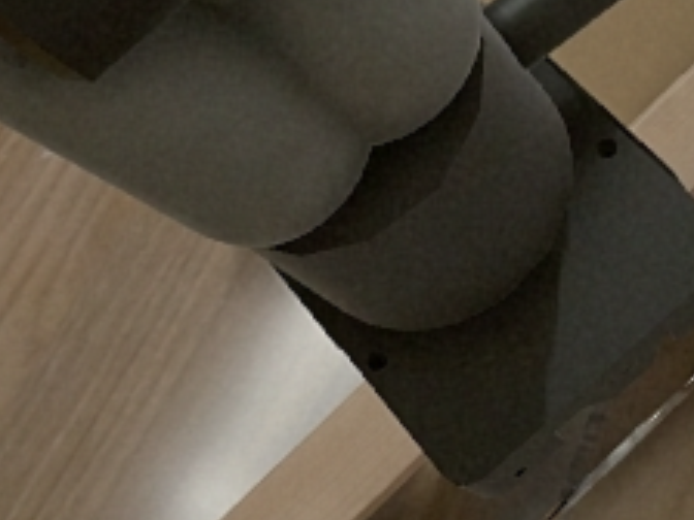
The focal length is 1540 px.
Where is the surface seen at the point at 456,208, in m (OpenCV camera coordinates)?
(0.018, -0.008, 0.254)

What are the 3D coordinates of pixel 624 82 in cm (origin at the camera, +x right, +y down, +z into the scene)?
(8.7, -5.7, 50.2)

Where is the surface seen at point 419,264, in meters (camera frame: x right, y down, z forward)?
(0.012, 0.001, 0.262)

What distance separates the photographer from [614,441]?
49.8 cm

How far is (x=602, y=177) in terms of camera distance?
285 millimetres

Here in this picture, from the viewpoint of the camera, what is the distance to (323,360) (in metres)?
0.52

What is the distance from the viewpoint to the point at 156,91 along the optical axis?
0.23 meters

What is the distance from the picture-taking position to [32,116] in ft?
0.77

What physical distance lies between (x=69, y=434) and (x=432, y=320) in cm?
24.3

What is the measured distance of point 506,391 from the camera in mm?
280

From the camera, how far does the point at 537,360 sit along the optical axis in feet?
0.92

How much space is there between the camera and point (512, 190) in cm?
26.5

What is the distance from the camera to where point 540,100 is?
0.911 ft
